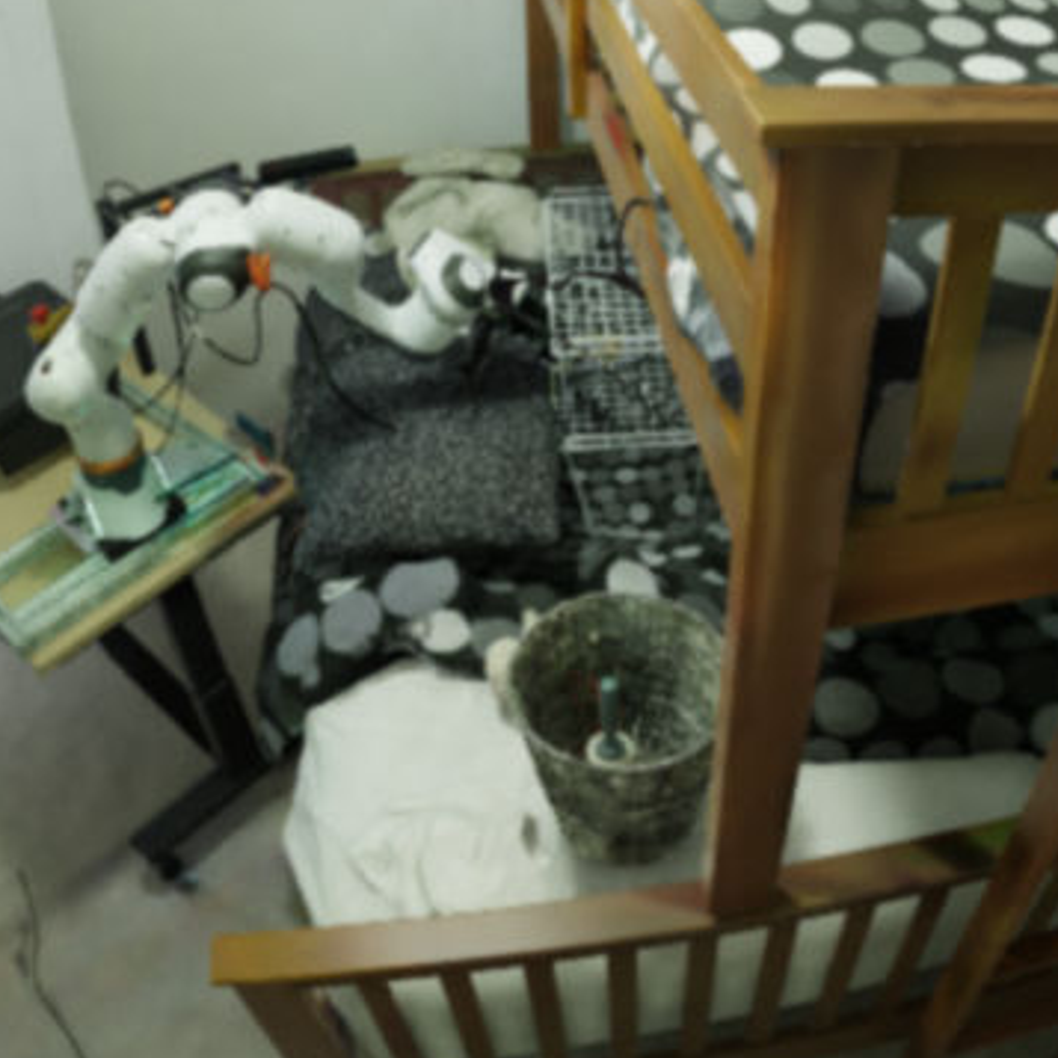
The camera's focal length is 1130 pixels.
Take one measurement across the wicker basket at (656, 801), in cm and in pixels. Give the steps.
True size ≈ 35.5 cm
Opposite edges: (595, 861), (620, 590)
Size in pixels = √((620 − 595)² + (861 − 590)²) = 272 px
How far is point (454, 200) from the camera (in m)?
2.574
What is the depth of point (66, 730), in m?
2.387
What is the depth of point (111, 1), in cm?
235.5
